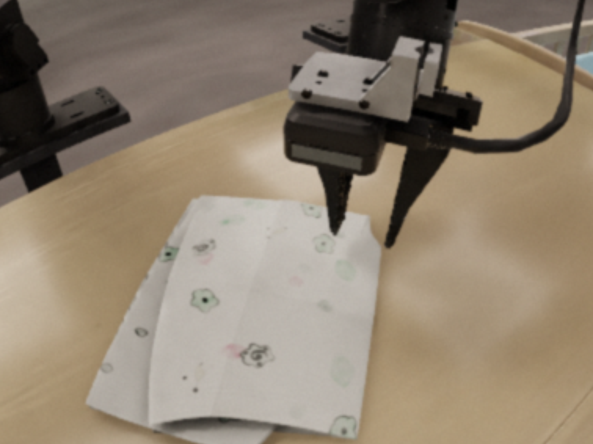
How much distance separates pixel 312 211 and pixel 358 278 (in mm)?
69

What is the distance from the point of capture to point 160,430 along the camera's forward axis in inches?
9.05

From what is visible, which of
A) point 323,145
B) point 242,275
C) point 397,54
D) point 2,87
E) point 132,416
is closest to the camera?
point 397,54

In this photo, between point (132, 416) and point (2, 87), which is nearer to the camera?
point (132, 416)

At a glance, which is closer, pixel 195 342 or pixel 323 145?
pixel 323 145

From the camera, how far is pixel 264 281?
0.971 feet

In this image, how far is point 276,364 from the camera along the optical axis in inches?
9.99

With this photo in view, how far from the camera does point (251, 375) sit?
24.6 centimetres

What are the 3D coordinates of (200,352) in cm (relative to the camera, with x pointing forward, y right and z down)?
(25.4, -5.1, 6.8)

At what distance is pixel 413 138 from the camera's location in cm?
20.4

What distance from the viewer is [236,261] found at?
30.7 centimetres

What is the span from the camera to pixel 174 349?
25.6 cm

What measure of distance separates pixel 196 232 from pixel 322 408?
152 millimetres

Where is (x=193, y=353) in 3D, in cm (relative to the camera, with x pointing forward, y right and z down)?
(25.3, -5.5, 6.9)

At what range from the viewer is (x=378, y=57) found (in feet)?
0.816

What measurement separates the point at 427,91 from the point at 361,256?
6.30 inches

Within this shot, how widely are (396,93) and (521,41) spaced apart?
60.9 centimetres
